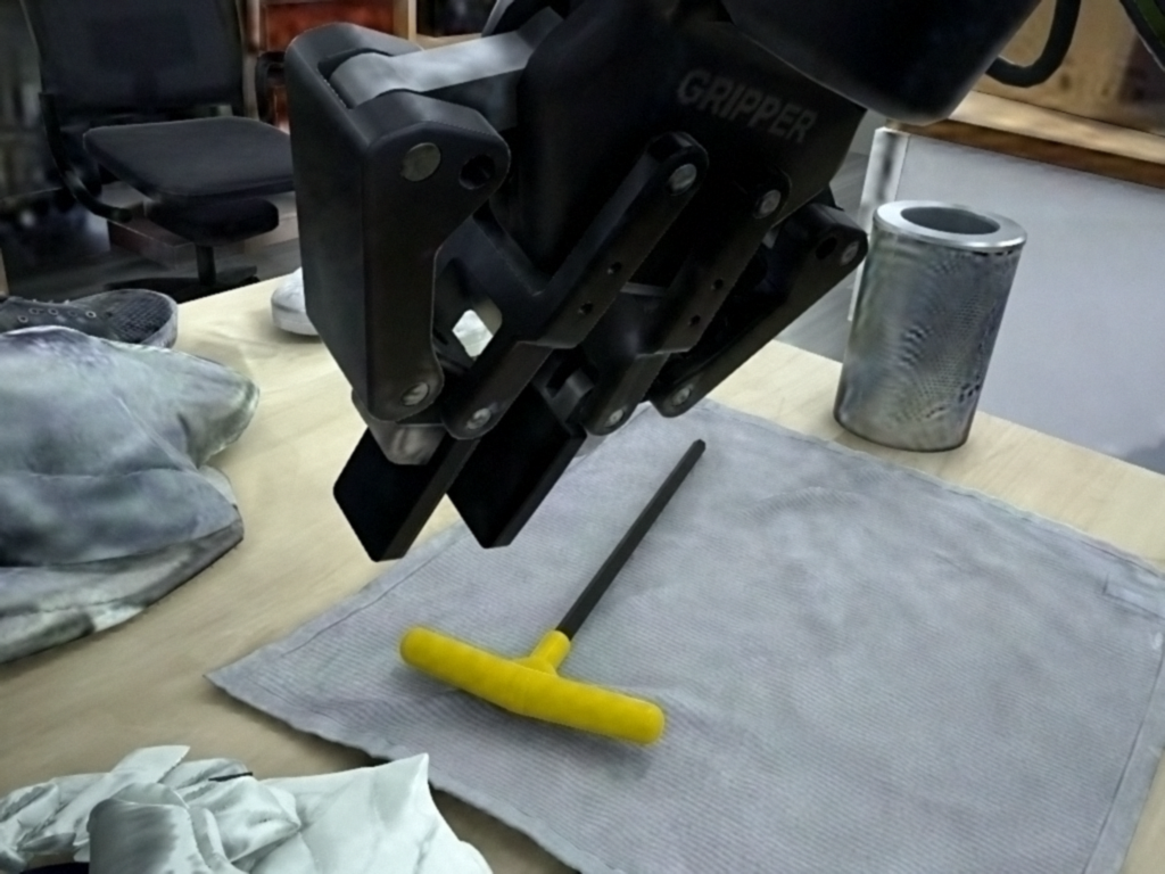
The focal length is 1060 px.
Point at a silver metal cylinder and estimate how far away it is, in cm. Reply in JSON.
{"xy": [894, 401], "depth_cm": 72.2}
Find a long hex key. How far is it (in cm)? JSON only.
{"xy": [598, 707], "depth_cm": 45.2}
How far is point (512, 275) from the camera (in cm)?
18.4
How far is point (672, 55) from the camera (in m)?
0.158
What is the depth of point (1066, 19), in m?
0.222
